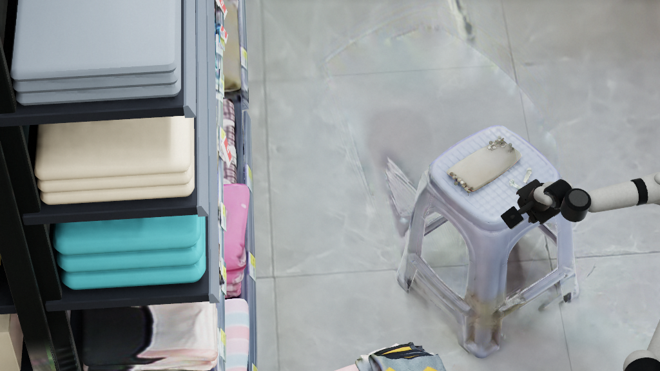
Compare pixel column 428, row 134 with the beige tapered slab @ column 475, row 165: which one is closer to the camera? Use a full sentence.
Between pixel column 428, row 134 and the beige tapered slab @ column 475, row 165, the one closer to the camera is the beige tapered slab @ column 475, row 165.
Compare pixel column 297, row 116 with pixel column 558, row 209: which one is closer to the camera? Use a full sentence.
Between pixel column 297, row 116 and pixel column 558, row 209, the one closer to the camera is pixel column 558, row 209.
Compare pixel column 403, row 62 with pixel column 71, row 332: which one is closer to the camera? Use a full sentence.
Between pixel column 403, row 62 and pixel column 71, row 332, the one closer to the camera is pixel column 71, row 332.
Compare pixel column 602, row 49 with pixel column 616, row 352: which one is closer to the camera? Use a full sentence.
Between pixel column 602, row 49 and pixel column 616, row 352, the one closer to the camera is pixel column 616, row 352.
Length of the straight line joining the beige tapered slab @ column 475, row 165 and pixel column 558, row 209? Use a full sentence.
A straight line from the beige tapered slab @ column 475, row 165 to pixel column 558, row 209 would be 41 cm long.
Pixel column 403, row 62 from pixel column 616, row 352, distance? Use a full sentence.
Measured in 3D, the distance from pixel column 403, row 62 to pixel column 616, row 352 is 128 cm.
